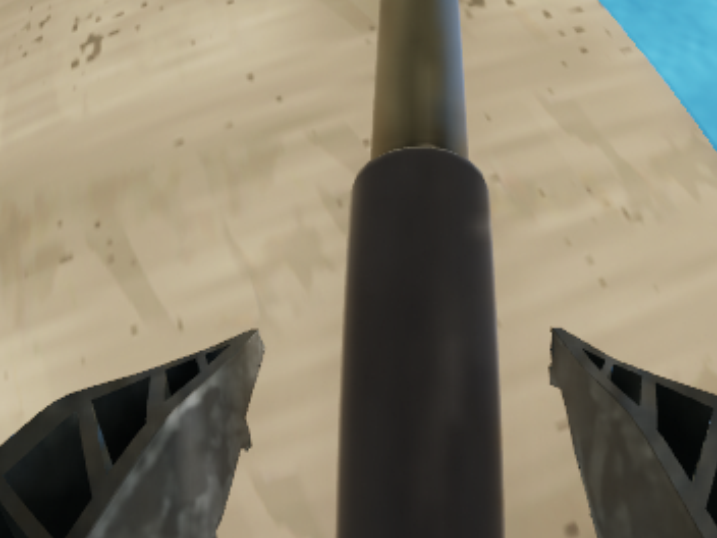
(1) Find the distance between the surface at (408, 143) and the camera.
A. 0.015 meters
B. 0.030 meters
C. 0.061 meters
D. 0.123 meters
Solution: D
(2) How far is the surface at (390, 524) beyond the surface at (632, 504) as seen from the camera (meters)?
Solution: 0.029 meters
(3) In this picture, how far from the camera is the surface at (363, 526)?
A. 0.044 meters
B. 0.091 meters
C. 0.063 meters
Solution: B
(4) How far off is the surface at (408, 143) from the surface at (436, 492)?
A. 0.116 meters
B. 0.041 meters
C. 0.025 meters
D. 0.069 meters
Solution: D
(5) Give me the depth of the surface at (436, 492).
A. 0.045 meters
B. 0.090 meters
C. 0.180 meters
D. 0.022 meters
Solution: B
